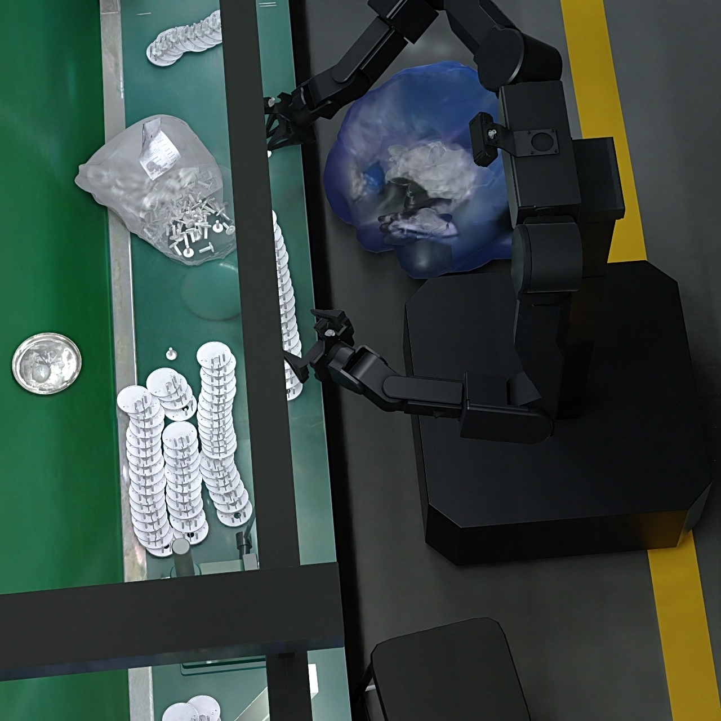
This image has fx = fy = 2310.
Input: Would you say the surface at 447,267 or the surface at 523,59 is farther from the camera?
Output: Probably the surface at 447,267.
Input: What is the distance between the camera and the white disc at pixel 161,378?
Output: 4.41 m, roughly.
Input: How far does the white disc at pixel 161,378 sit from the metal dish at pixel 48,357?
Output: Approximately 0.23 m.
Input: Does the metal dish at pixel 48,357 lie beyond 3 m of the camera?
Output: Yes.
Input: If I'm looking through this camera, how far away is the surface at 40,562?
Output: Estimated at 4.25 m.
